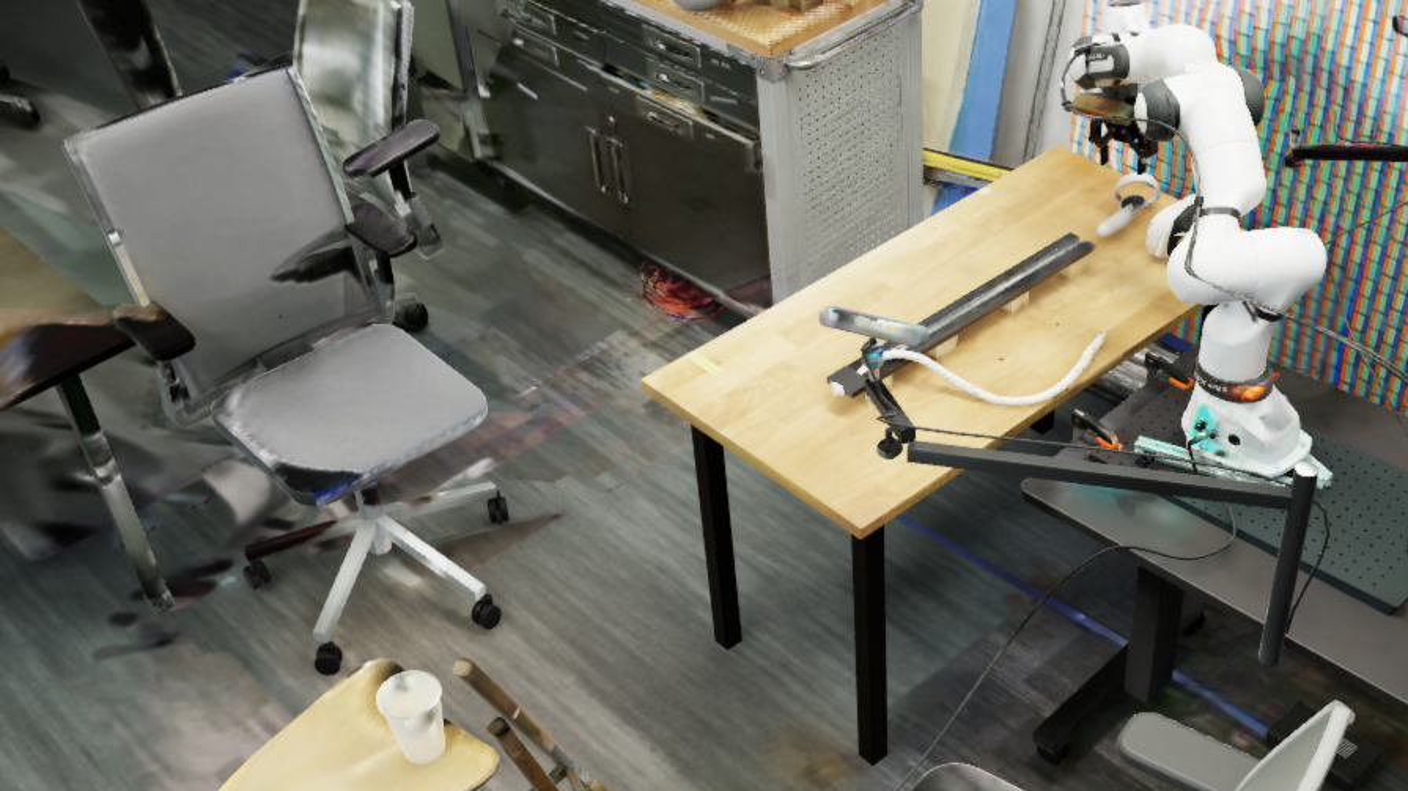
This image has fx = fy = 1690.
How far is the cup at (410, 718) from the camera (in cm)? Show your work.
True size ~ 13.7 cm
Edge pixels: (407, 671), (413, 762)
Size in the image = sqrt((413 - 407)**2 + (762 - 671)**2) = 91 px
Depth = focal length * true size / size in the image = 1690 * 13.7 / 91 = 254.4 cm
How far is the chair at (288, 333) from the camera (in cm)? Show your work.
True size ~ 105.6 cm
Edge pixels: (188, 93), (380, 553)
Size in the image = sqrt((380 - 188)**2 + (553 - 93)**2) = 498 px
Depth = focal length * true size / size in the image = 1690 * 105.6 / 498 = 358.4 cm
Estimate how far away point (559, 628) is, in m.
3.767
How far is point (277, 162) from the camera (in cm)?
359.0
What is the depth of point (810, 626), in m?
3.737
